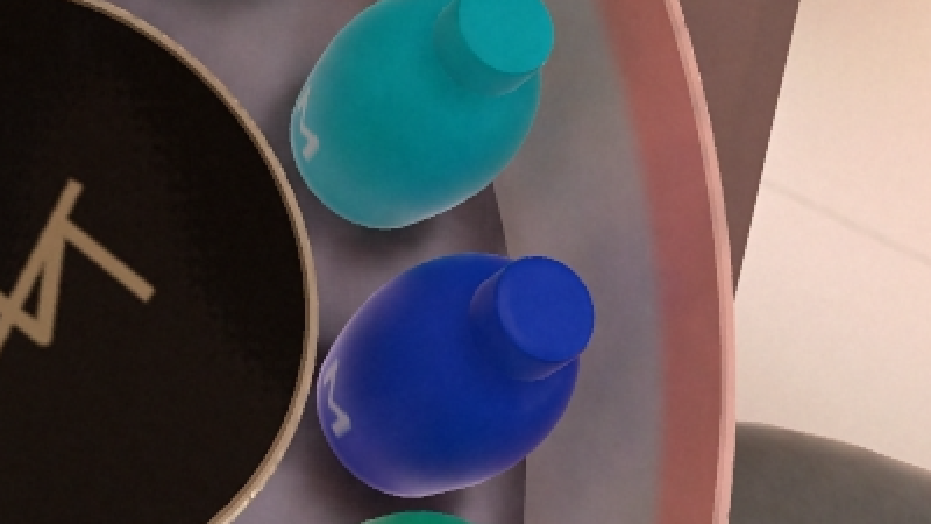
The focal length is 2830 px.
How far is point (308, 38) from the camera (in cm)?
37.5
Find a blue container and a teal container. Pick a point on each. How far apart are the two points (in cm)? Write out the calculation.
Blue container: pixel (413, 362), depth ~ 33.0 cm
Teal container: pixel (401, 64), depth ~ 34.2 cm
Offset in the image plane ~ 3.5 cm
Depth offset = 34.2 - 33.0 = 1.2 cm
Total distance = sqrt(offset in the image plane**2 + depth offset**2) = sqrt(3.5**2 + 1.2**2) = 3.7 cm
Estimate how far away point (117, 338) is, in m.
0.317
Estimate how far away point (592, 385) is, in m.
0.351
